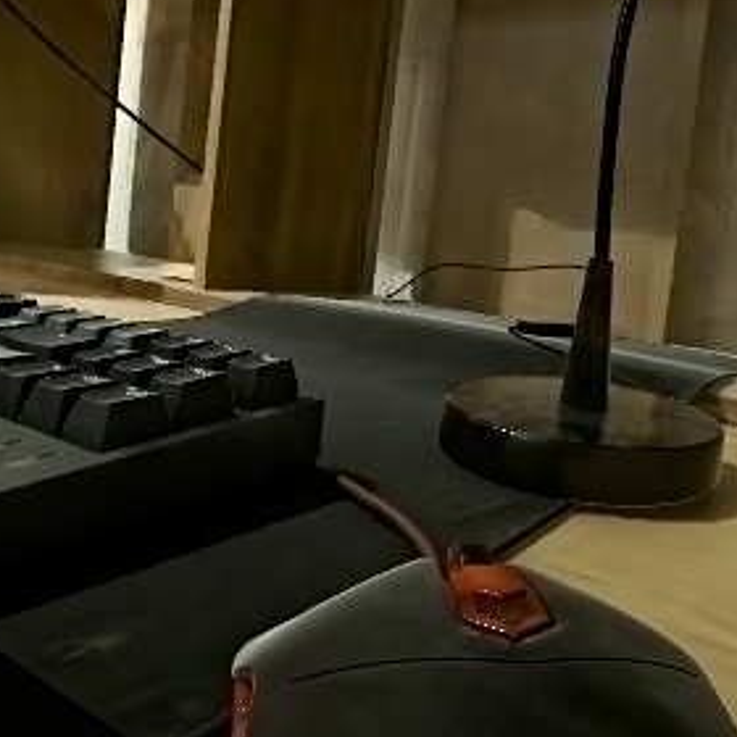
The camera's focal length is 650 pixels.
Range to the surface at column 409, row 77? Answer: 848 mm
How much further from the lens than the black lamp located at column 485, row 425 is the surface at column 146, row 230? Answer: 1006 mm
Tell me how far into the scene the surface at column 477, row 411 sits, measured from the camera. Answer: 247 mm
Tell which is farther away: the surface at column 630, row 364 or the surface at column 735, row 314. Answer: The surface at column 735, row 314
